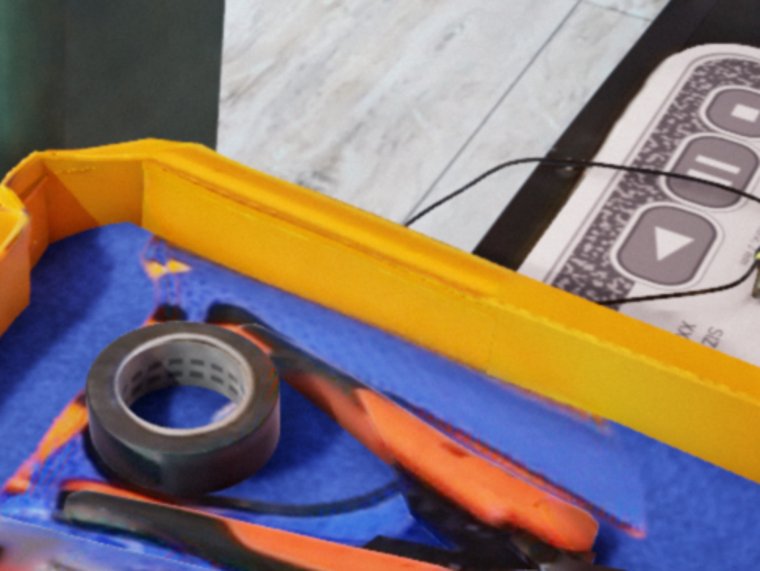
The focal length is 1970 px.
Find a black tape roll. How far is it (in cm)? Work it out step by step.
Position in the image: (219, 465)
Endpoints: (87, 407), (279, 407)
Size in the image = 279 - 87 = 192 px
Real size ~ 5.4 cm
Distance = focal length * real size / size in the image = 1970 * 5.4 / 192 = 55.4 cm
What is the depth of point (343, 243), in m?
0.593
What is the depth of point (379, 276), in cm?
59.2
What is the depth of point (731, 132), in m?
0.857
